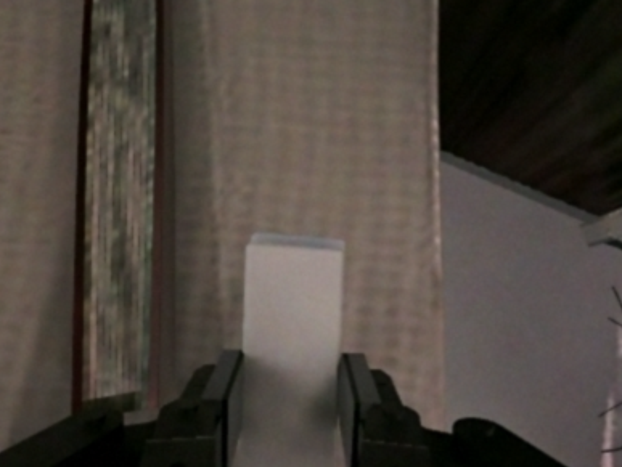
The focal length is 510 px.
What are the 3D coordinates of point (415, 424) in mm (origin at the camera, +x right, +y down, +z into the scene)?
(23, 42, 108)

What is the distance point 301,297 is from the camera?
0.15m

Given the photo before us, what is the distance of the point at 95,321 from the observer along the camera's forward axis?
18.9 cm

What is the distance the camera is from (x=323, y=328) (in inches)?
5.86

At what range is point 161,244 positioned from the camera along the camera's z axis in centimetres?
20.1

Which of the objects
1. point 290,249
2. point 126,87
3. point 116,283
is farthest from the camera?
point 126,87

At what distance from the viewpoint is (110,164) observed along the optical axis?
0.676 ft

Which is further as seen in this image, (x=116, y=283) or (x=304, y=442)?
(x=116, y=283)

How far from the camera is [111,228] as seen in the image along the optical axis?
0.654 feet

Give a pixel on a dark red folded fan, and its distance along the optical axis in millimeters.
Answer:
[114, 332], 189 millimeters

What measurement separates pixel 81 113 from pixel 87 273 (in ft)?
0.22

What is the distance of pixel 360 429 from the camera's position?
117 mm

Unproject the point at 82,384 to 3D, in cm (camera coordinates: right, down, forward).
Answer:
(-8.2, 5.5, 18.2)

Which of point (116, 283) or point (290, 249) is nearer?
point (290, 249)

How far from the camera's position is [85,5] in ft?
0.73

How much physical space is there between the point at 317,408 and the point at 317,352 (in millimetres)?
17
